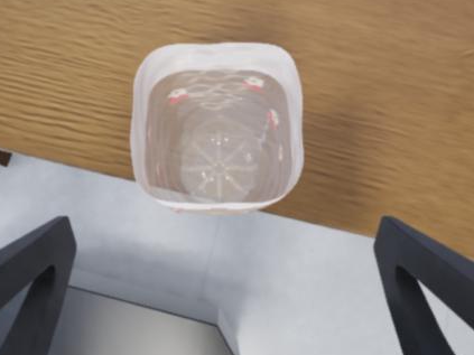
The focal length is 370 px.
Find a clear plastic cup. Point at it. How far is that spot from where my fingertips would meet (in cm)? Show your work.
Where the fingertips would meet: pixel (225, 231), depth ≈ 11.6 cm
Clear plastic cup: pixel (230, 139), depth ≈ 23.6 cm
Forward = object depth - fingertip depth = 23.6 - 11.6 = 12.0 cm
Right of the fingertips ≈ 0.4 cm
Down from the fingertips ≈ -3.4 cm
Total distance = √(forward² + right² + down²) = √(12.0² + 0.4² + (-3.4)²) = 12.5 cm
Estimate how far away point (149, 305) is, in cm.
69.7
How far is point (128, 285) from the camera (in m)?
0.859
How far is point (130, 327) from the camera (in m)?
0.671
